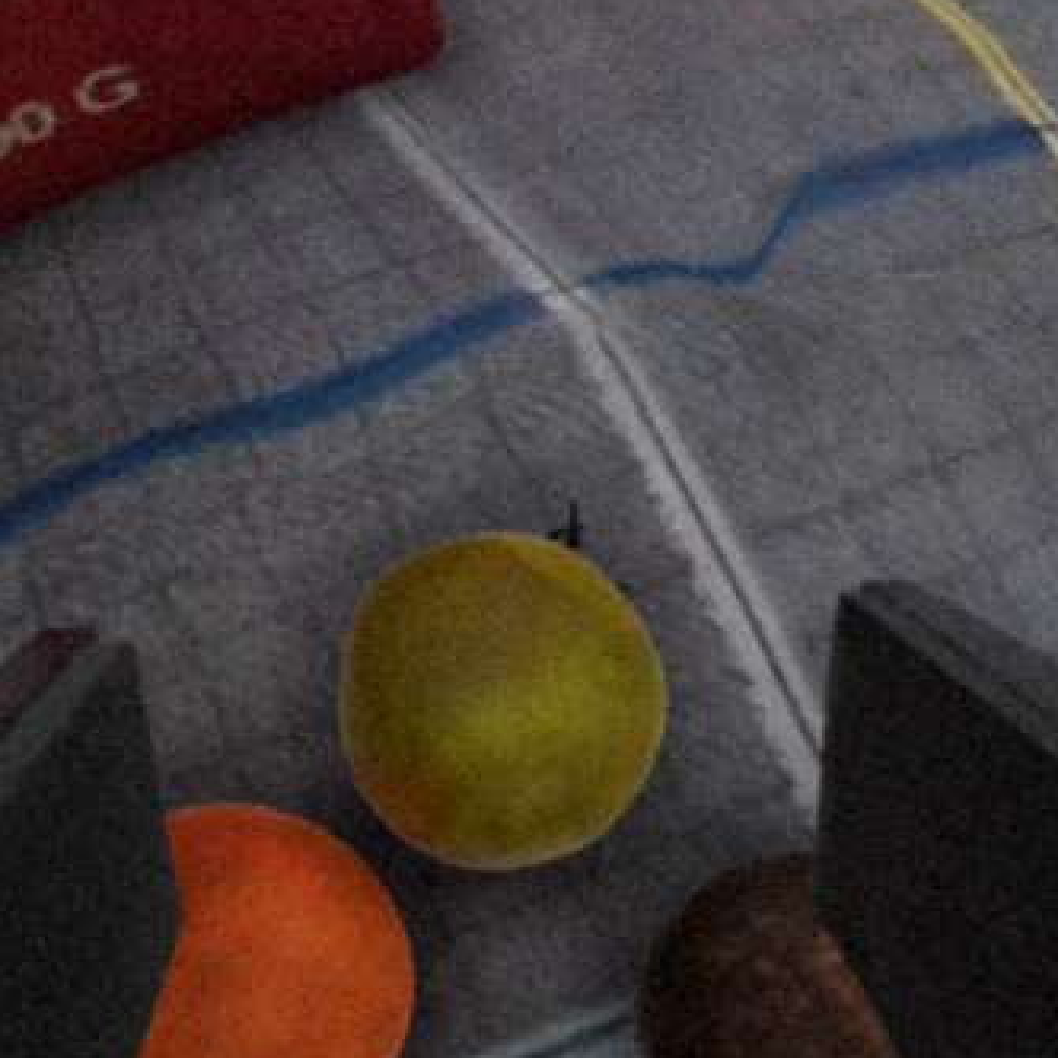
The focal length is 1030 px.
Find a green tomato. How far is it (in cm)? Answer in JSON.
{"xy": [552, 705], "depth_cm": 9.8}
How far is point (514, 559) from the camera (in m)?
0.10
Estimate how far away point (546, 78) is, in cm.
16.2
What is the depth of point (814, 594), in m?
0.14
